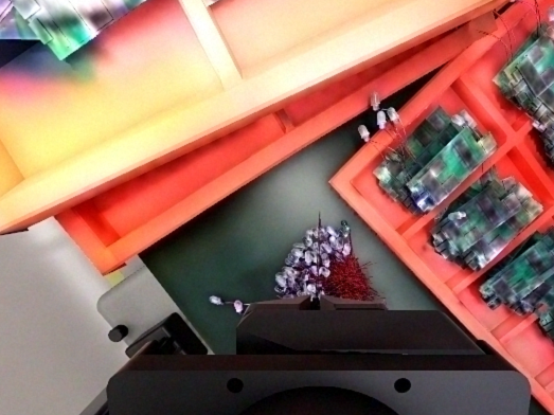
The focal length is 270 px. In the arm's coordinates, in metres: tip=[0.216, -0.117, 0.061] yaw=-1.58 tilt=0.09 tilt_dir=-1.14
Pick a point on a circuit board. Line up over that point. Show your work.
Circuit board: at (524, 265)
Going straight down, the gripper lands at: (307, 269)
Offset right in the picture ≈ 0.198 m
Offset up in the picture ≈ 0.005 m
Picture right, in the arm's axes = (cos(yaw), sin(yaw)) = (cos(-1.58), sin(-1.58)) = (-0.009, -1.000)
Picture up, in the arm's axes = (-sin(yaw), cos(yaw)) = (1.000, -0.009)
Move = offset right · picture right + offset up · picture up = 0.198 · (-0.009, -1.000) + 0.005 · (1.000, -0.009) = (0.003, -0.198) m
Target = tip + move = (0.216, -0.117) + (0.003, -0.198) = (0.219, -0.315) m
Distance to move = √(0.003² + (-0.198)²) = 0.198 m
Lined up before moving (within 0.02 m)? 0.198 ≥ 0.02, so no
